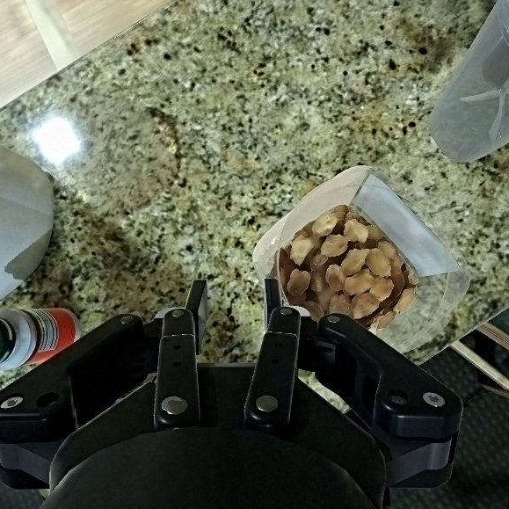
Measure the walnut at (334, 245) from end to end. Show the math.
True size ≈ 2.1 cm
Endpoints: (323, 243), (347, 248)
Size in pixels = √((347 − 323)² + (248 − 243)²) = 25 px
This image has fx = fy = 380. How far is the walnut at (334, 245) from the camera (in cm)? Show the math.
Distance from the camera = focal length × true size / size in pixels = 380 × 2.1 / 25 = 31.9 cm
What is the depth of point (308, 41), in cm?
43.9
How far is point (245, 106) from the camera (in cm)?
43.2
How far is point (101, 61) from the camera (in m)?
0.465
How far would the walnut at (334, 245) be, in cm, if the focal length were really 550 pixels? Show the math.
Distance from the camera = focal length × true size / size in pixels = 550 × 2.1 / 25 = 46.2 cm
